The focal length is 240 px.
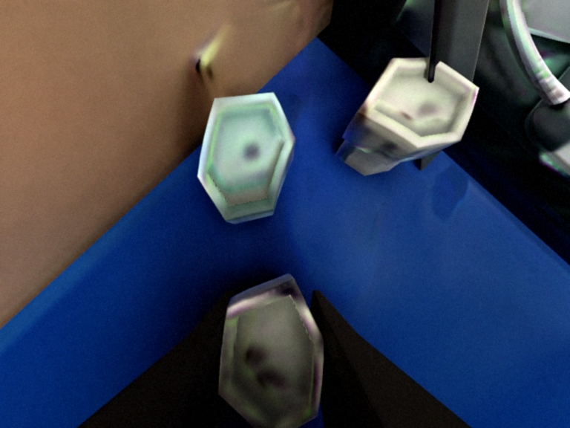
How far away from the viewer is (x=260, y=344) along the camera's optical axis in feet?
0.279

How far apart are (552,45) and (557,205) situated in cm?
11.2

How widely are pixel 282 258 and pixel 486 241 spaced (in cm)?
12.5

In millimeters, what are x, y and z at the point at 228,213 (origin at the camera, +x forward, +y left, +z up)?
(91, 21, 0)

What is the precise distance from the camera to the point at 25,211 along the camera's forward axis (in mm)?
90

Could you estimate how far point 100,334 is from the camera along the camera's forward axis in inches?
5.14

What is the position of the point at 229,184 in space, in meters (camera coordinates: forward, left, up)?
(0.097, 0.022, 0.012)

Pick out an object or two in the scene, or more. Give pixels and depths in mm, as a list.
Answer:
- white cable (524, 39): 146 mm
- silvery hexagonal block (271, 355): 85 mm

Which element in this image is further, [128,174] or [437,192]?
[437,192]

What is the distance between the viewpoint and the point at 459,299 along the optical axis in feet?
0.469

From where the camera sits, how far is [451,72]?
10.2 cm

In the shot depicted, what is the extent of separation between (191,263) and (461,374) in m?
0.166

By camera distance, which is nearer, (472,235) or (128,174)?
(128,174)

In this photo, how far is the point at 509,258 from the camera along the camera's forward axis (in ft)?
0.485

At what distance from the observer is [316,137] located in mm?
151

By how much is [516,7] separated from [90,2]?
8.57 inches

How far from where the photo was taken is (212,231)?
0.141 m

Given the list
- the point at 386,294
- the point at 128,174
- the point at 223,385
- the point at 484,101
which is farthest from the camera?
the point at 484,101
